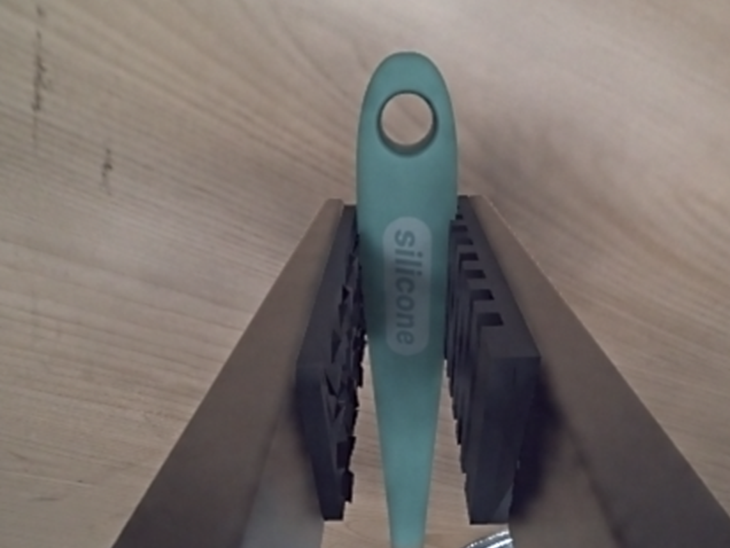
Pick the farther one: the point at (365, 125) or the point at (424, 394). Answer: point at (424, 394)
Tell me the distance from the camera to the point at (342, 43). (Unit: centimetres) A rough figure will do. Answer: 11
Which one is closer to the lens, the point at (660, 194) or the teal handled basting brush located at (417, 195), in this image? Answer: teal handled basting brush located at (417, 195)
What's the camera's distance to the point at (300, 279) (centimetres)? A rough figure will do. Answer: 4
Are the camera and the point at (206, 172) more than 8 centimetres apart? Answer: Yep.
